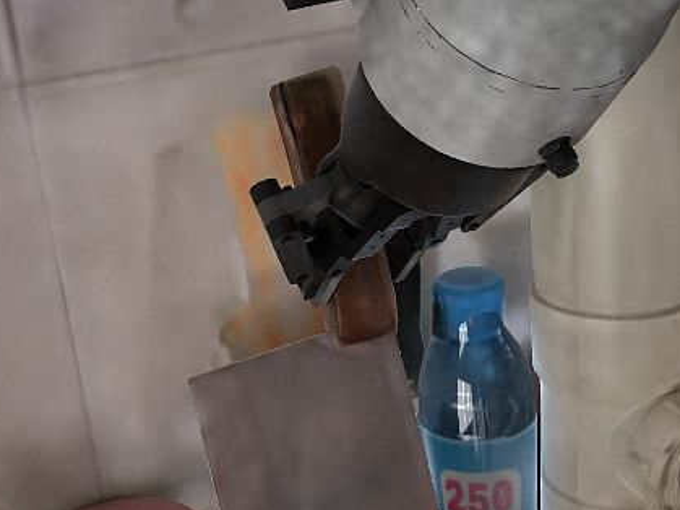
Query: I want to know how far pixel (375, 345) is from the camera. Answer in a sentence.
Result: I'd say 546 millimetres.
Query: What is the Euclidean distance between pixel (351, 244) and pixel (649, 65)? Tell me briefly.
Result: Around 142 millimetres.
Query: From where the camera stands, is pixel (622, 338) or pixel (523, 49) closer? Tell me briefly.
Result: Pixel (523, 49), I think.
Query: Checking: how far is pixel (289, 424) from my camera right now? Tell me briefly.
Result: About 534 millimetres.
Query: Depth of pixel (649, 65) from the viewer? Answer in a sentence.
Result: The depth is 472 millimetres.
Query: In this picture, how far from the camera is pixel (351, 244)? Tell me briefly.
Result: 470 millimetres, roughly.
